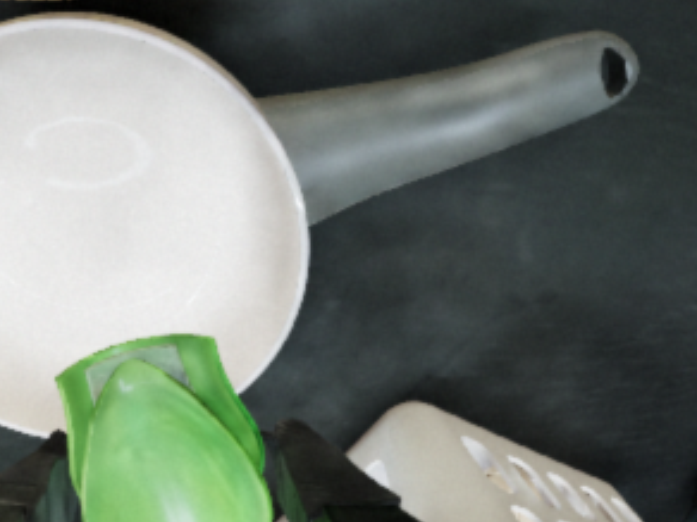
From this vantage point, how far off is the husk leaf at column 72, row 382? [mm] 93mm.
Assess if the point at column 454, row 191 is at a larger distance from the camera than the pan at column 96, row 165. Yes.
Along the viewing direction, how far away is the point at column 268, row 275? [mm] 172mm.
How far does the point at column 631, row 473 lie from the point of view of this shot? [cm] 29.5cm.
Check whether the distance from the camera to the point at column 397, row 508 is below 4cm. No.
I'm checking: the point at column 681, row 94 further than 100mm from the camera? Yes.
